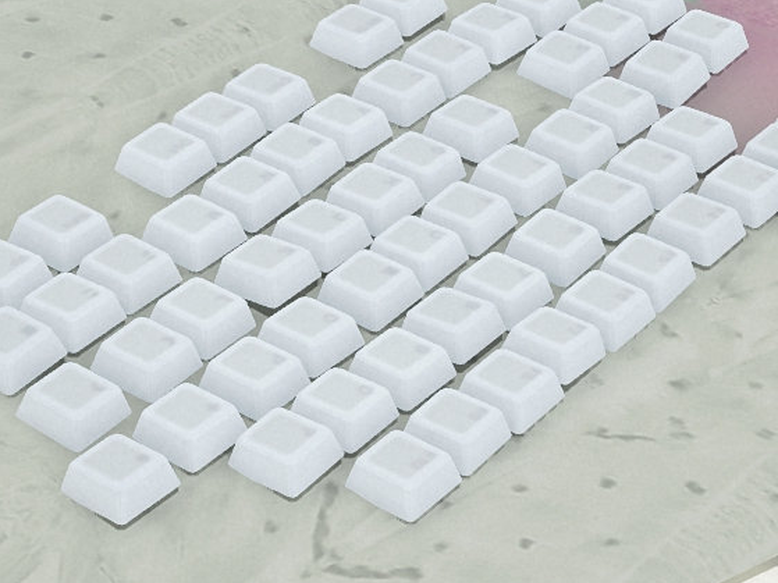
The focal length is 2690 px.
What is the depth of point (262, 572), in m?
0.474
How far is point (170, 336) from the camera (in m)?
0.515
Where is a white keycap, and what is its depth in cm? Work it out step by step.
Position in the image: (160, 167)
Opposite edges: (129, 141), (200, 177)
Apparent size = √((200 - 129)² + (177 - 141)²) = 80 px
Physical size ≈ 1.7 cm
Distance = focal length · physical size / apparent size = 2690 · 1.7 / 80 = 57.2 cm
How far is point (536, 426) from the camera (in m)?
0.512
